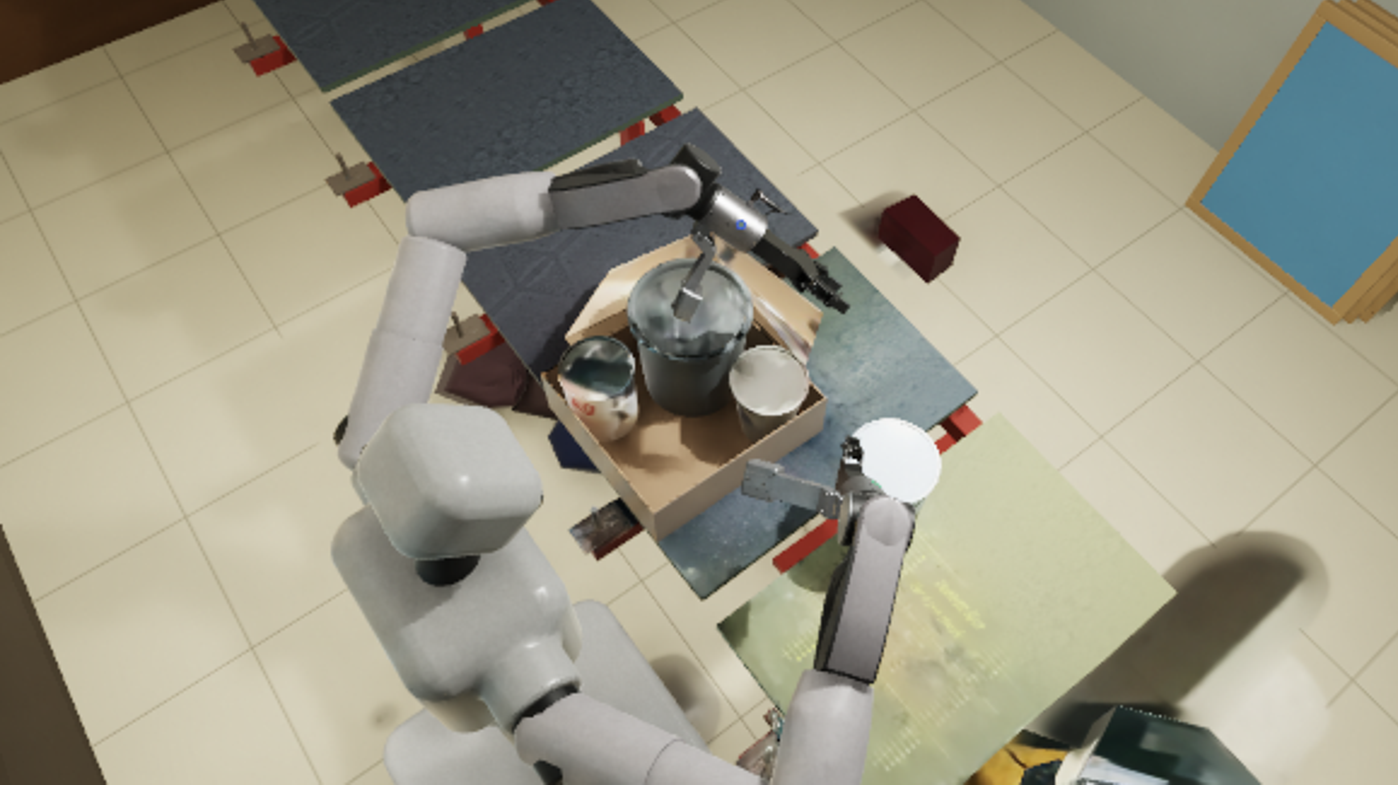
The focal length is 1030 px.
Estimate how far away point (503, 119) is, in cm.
207.2
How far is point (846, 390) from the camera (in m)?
1.765
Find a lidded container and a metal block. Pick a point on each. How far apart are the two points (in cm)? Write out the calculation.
Lidded container: pixel (604, 361), depth ≈ 160.6 cm
Metal block: pixel (595, 537), depth ≈ 161.9 cm
Offset in the image plane ≈ 27.9 cm
Depth offset = 161.9 - 160.6 = 1.3 cm
Distance = √(offset in the image plane² + depth offset²) = √(27.9² + 1.3²) = 27.9 cm
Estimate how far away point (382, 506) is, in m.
1.017
